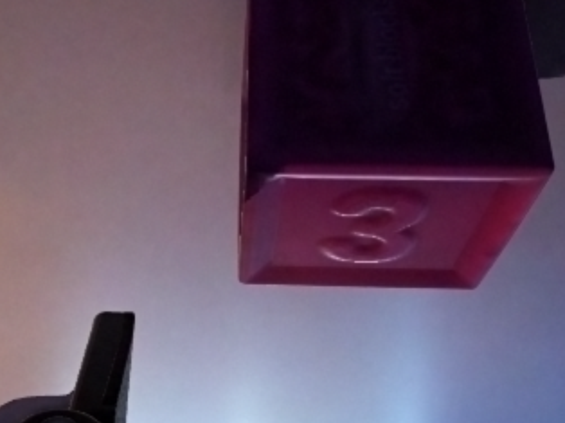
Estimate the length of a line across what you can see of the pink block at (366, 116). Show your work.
True size ≈ 5.4 cm
Endpoints: (241, 116), (545, 116)
Size in pixels = 545 - 241 = 304 px
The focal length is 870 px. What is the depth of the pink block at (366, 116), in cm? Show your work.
Depth = focal length * true size / size in pixels = 870 * 5.4 / 304 = 15.5 cm
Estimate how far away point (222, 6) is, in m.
0.198
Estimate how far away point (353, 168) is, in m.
0.153
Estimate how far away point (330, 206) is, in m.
0.169
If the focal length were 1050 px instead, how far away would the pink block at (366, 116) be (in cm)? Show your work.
Depth = focal length * true size / size in pixels = 1050 * 5.4 / 304 = 18.7 cm
